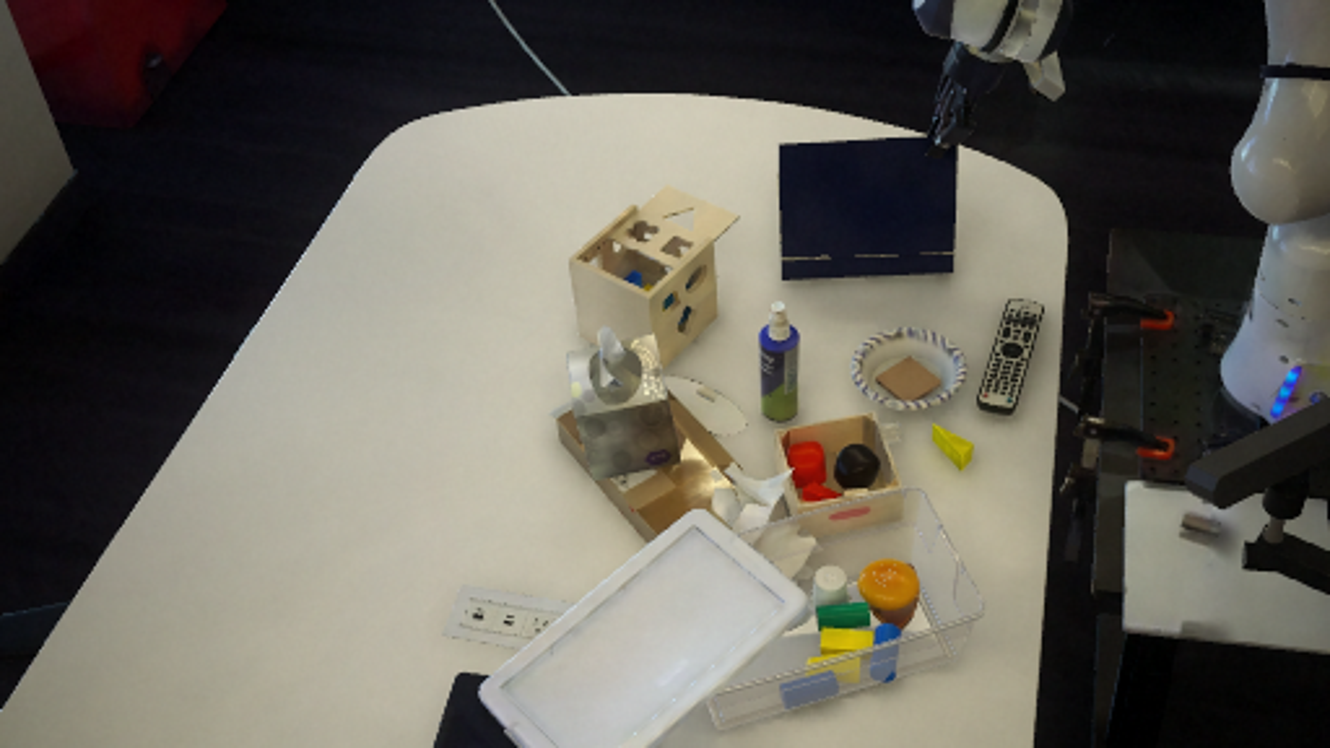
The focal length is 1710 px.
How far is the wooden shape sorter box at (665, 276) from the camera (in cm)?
235.1
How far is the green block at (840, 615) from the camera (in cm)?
200.0
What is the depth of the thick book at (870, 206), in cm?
233.2
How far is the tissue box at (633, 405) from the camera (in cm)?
202.7
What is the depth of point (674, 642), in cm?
185.5
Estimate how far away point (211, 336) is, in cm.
353.8
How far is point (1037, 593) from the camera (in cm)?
201.0
